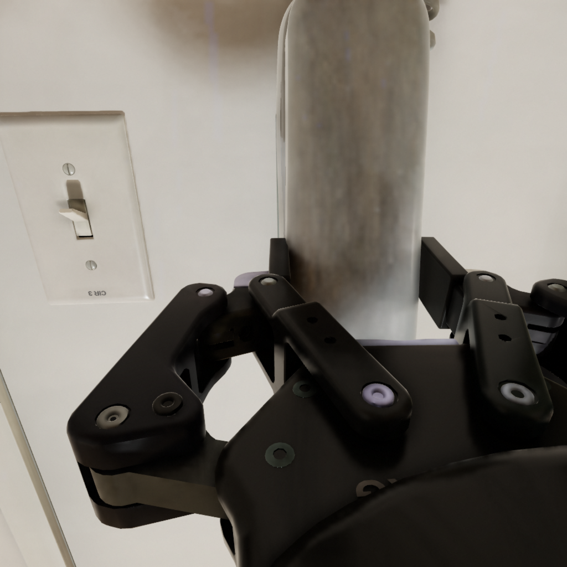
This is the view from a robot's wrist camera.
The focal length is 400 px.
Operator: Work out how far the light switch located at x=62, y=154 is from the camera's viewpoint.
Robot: 22 cm
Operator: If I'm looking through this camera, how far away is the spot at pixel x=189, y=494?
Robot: 7 cm
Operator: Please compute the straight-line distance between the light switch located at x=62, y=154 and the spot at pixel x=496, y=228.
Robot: 27 cm
